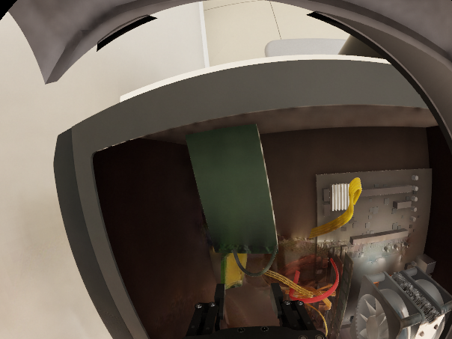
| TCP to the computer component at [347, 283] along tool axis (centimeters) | 3 |
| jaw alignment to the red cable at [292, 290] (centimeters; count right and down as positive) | 6, 4 |
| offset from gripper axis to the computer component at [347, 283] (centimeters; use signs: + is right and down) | 13, 3 |
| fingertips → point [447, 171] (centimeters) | 29 |
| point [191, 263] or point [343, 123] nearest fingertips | point [191, 263] |
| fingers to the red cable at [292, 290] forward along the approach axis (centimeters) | 5 |
